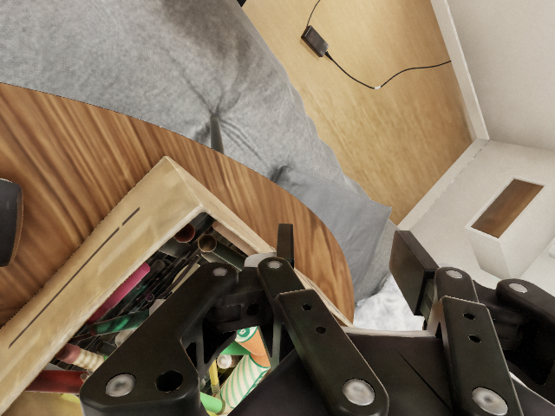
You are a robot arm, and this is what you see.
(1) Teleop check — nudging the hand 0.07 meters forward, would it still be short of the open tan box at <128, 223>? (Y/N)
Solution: N.
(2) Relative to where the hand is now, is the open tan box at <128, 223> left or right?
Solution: Left, I think.
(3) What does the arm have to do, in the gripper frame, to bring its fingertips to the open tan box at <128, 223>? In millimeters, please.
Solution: Move the gripper 132 millimeters left, 13 millimeters down and 52 millimeters forward.
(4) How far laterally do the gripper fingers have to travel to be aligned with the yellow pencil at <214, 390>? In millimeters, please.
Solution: Estimate: 96 millimeters left.
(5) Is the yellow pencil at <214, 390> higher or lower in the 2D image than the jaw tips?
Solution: In the 2D image, the yellow pencil at <214, 390> appears lower than the jaw tips.
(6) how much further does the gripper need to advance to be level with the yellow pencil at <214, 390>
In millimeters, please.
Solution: That'd be 93 millimeters.
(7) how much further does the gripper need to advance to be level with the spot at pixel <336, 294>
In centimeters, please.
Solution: The spot at pixel <336, 294>: 21.5 centimeters.
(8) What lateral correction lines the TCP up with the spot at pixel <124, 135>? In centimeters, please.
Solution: 14.8 centimeters left, roughly.
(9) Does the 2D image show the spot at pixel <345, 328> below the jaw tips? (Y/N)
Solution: Y.
